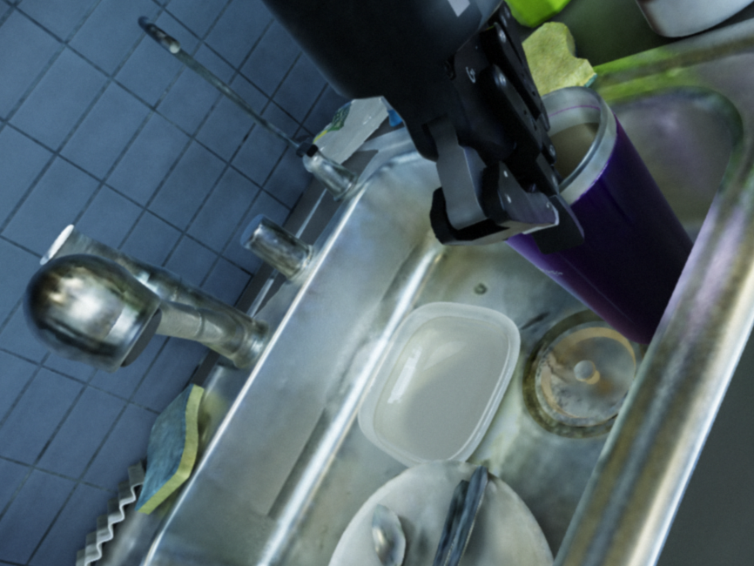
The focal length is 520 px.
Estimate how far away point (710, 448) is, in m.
0.186
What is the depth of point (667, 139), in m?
0.314
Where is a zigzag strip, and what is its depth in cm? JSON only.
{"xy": [87, 556], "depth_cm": 52.7}
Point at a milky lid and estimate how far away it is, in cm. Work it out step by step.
Position in the image: (420, 387)
Edges: (399, 461), (476, 306)
Span in pixels = √((476 - 399)² + (461 - 306)²) = 173 px
Actual span ≈ 15.1 cm
Distance = focal length · actual span / span in pixels = 520 · 15.1 / 173 = 45.4 cm
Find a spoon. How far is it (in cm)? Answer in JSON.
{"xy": [385, 532], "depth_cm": 41.9}
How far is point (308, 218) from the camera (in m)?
0.616
